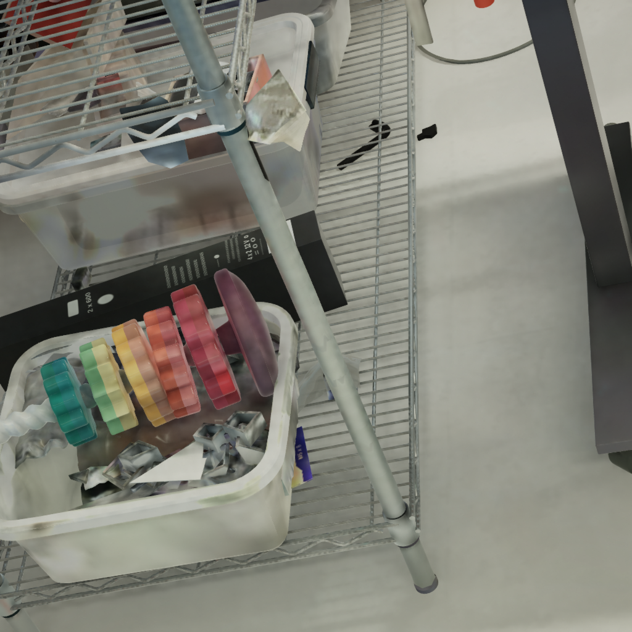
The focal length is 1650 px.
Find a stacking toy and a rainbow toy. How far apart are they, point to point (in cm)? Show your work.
Stacking toy: at (110, 406), depth ≈ 183.2 cm
Rainbow toy: at (261, 358), depth ≈ 181.6 cm
Offset across the image ≈ 17.8 cm
Depth offset = 183.2 - 181.6 = 1.6 cm
Total distance = sqrt(offset across the image^2 + depth offset^2) = sqrt(17.8^2 + 1.6^2) = 17.9 cm
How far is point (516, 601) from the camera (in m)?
1.87
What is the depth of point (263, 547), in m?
1.84
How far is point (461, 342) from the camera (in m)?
2.21
